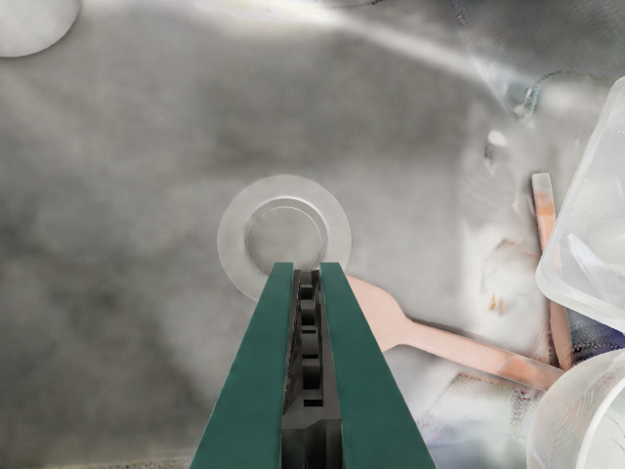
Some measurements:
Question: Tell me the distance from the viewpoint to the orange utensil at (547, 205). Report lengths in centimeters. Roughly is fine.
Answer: 25 centimeters

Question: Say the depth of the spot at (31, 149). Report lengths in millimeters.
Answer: 219 millimeters

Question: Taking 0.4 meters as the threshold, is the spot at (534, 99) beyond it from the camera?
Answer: nope

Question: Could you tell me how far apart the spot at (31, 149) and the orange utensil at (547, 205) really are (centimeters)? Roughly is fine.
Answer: 33 centimeters

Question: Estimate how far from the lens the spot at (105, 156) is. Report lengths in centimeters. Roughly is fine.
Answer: 22 centimeters

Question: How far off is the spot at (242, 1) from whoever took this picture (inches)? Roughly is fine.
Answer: 10 inches

